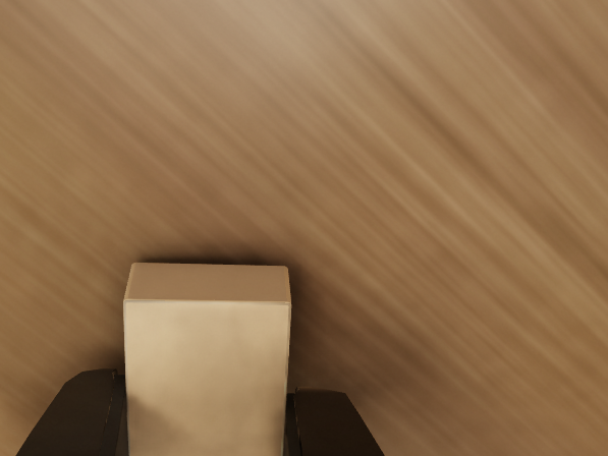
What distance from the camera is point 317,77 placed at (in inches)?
6.52

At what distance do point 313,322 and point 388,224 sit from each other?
2.6cm

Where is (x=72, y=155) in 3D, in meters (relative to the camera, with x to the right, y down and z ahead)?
(-0.043, -0.013, 0.168)

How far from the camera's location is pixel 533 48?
0.547 feet

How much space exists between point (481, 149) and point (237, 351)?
2.30 inches

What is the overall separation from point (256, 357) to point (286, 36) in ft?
0.189

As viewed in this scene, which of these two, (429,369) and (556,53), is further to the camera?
(429,369)

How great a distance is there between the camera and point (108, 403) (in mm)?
164

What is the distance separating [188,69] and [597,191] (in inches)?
3.16

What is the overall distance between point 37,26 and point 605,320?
0.124 meters

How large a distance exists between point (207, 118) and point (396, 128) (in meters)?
0.035

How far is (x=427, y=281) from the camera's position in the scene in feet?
0.608

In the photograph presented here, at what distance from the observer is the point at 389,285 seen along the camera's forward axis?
0.607 ft

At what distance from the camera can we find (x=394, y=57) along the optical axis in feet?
0.542

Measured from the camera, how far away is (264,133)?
6.67 inches

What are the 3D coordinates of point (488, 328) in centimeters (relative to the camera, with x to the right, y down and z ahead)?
(3.7, 2.0, 19.1)

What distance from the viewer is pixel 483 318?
0.190 metres

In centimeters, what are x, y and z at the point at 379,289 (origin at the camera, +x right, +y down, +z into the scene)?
(1.5, 1.2, 18.5)

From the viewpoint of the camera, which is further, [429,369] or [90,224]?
[429,369]

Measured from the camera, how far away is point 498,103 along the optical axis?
17.1 cm
